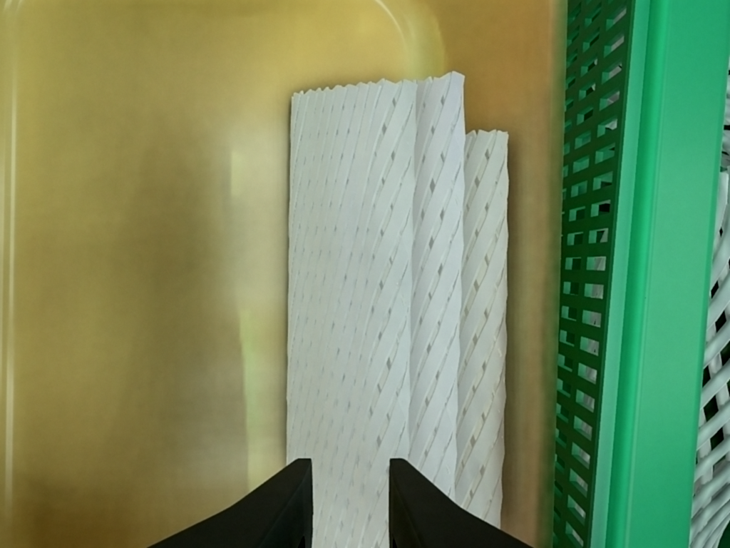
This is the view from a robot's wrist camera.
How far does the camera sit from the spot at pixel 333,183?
16.9 cm

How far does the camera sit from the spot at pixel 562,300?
19.3 cm

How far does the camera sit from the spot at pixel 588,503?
16.1 cm

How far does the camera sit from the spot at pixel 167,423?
19.3 cm

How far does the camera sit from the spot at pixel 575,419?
17.5 cm

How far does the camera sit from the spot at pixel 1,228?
18.1 cm

